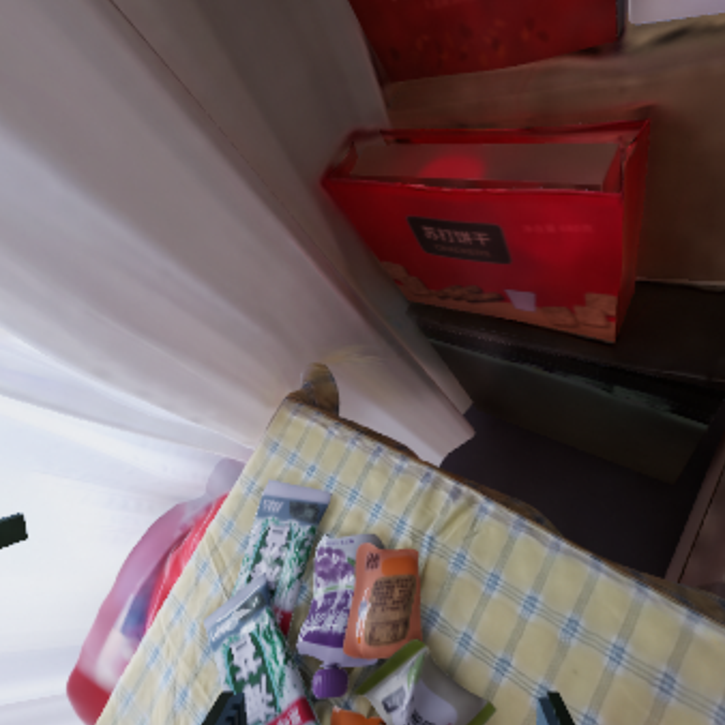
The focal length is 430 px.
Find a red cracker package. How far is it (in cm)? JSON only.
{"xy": [590, 277], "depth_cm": 44.3}
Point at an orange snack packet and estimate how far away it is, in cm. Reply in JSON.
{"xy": [389, 625], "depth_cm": 32.3}
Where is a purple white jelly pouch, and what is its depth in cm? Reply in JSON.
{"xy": [331, 599], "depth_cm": 35.7}
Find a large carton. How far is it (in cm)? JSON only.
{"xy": [721, 146], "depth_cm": 35.9}
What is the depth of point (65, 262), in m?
0.31
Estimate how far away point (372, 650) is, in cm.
32.4
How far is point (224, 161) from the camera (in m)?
0.35
